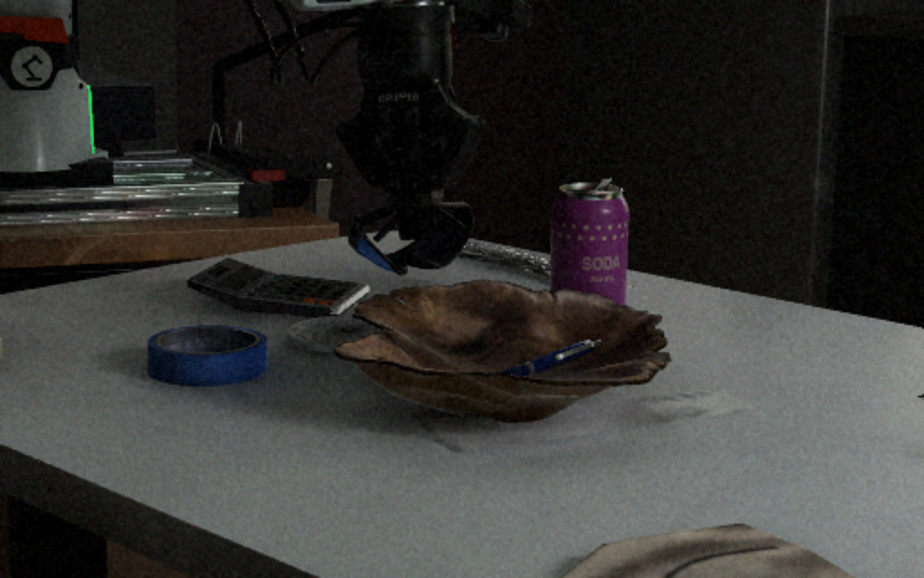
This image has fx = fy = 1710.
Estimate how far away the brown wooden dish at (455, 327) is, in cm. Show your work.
Physical span ≈ 22.0 cm
Edge pixels: (364, 335), (664, 370)
Apparent span = √((664 - 364)² + (370 - 335)²) = 302 px
Depth = focal length · physical span / apparent span = 1710 · 22.0 / 302 = 124.6 cm
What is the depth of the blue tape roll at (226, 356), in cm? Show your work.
Physical span ≈ 9.0 cm
Edge pixels: (147, 355), (266, 355)
Apparent span = 266 - 147 = 119 px
Depth = focal length · physical span / apparent span = 1710 · 9.0 / 119 = 129.3 cm
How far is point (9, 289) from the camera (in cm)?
174.8
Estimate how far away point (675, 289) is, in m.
1.638
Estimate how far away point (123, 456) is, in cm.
113.0
